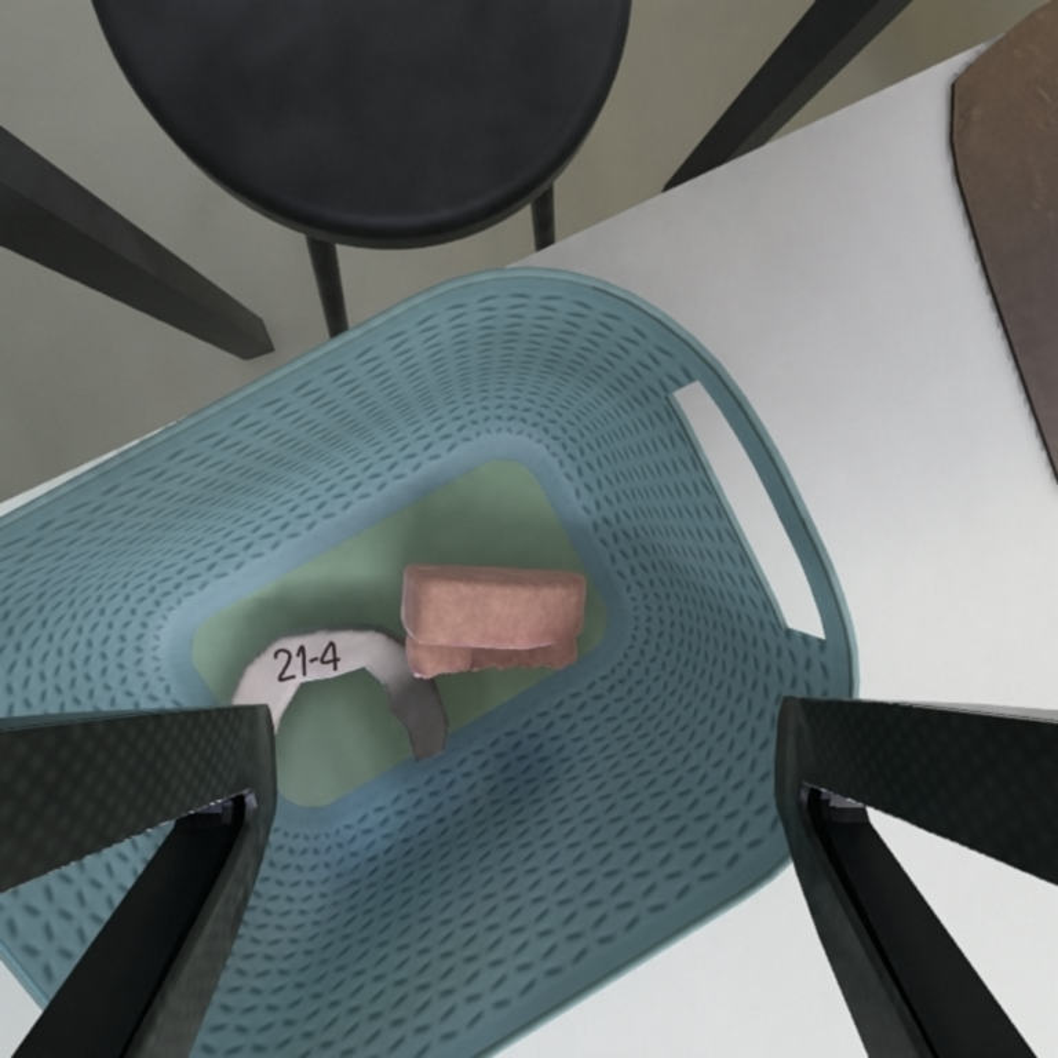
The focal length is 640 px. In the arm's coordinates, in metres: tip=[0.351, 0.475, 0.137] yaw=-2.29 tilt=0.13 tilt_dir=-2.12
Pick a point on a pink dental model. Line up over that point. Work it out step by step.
Pink dental model: at (540, 604)
Where the gripper would land: (488, 613)
Gap right in the picture: about 0.013 m
Gap up in the picture: about 0.001 m
Picture right, in the arm's axes = (cos(yaw), sin(yaw)) = (cos(-2.29), sin(-2.29)) = (-0.659, -0.752)
Picture up, in the arm's axes = (-sin(yaw), cos(yaw)) = (0.752, -0.659)
Move = gap right * picture right + gap up * picture up = 0.013 * (-0.659, -0.752) + 0.001 * (0.752, -0.659) = (-0.008, -0.010) m
Target = tip + move = (0.351, 0.475) + (-0.008, -0.010) = (0.343, 0.465) m
Distance to move = sqrt((-0.008)^2 + (-0.010)^2) = 0.013 m
Already lined up (within 0.02 m)? 0.013 < 0.02, so yes
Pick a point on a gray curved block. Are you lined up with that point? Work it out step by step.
Gray curved block: at (390, 661)
Where the gripper would land: (488, 613)
Gap right in the picture: about -0.025 m
Gap up in the picture: about -0.018 m
Picture right, in the arm's axes = (cos(yaw), sin(yaw)) = (cos(-2.29), sin(-2.29)) = (-0.659, -0.752)
Picture up, in the arm's axes = (-sin(yaw), cos(yaw)) = (0.752, -0.659)
Move = gap right * picture right + gap up * picture up = -0.025 * (-0.659, -0.752) + (-0.018) * (0.752, -0.659) = (0.003, 0.031) m
Target = tip + move = (0.351, 0.475) + (0.003, 0.031) = (0.354, 0.506) m
Distance to move = sqrt(0.003^2 + 0.031^2) = 0.031 m
Lined up (within 0.02 m)? 0.031 >= 0.02, so no
